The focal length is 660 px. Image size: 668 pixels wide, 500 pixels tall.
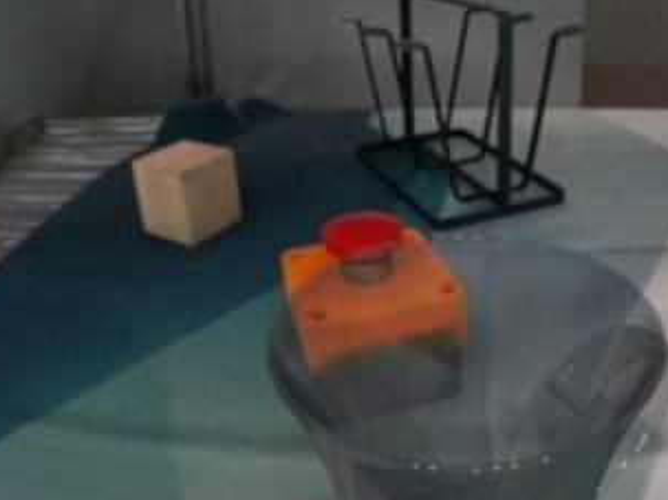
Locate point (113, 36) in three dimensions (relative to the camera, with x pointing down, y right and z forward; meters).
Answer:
(-0.285, -0.317, 0.862)

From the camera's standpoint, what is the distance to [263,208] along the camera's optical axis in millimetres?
572

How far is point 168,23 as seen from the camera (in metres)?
0.840

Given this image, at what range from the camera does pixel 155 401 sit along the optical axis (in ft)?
1.161

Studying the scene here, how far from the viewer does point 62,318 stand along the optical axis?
0.435 metres

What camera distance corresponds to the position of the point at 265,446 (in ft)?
1.044

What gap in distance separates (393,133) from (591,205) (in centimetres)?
27.2

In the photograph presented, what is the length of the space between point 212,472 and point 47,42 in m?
0.792

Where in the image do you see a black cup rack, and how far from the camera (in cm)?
(503, 155), 48.9 cm

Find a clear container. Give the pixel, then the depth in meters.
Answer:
(475, 424), 0.202 meters

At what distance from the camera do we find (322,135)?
737 millimetres

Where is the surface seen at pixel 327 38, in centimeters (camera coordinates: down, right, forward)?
(-26.6, -1.3, 81.3)

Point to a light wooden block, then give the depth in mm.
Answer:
(177, 186), 494 mm

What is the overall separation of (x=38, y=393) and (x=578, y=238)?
385 millimetres

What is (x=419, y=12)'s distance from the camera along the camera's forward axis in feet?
2.546

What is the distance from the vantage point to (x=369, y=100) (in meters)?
0.842
